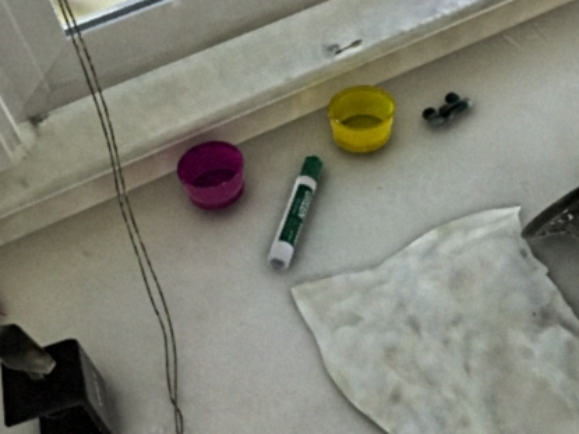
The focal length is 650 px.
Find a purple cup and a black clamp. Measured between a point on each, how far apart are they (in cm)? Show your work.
Purple cup: at (214, 180), depth ≈ 60.0 cm
Black clamp: at (42, 394), depth ≈ 41.0 cm
Offset across the image ≈ 18.1 cm
Depth offset = 60.0 − 41.0 = 19.0 cm
Total distance = √(offset across the image² + depth offset²) = √(18.1² + 19.0²) = 26.2 cm
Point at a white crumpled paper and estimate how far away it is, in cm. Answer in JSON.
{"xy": [493, 384], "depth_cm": 43.1}
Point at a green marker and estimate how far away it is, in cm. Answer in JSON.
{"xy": [306, 189], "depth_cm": 55.8}
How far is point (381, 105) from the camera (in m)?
0.603
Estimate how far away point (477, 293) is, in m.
0.465
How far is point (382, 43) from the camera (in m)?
0.579
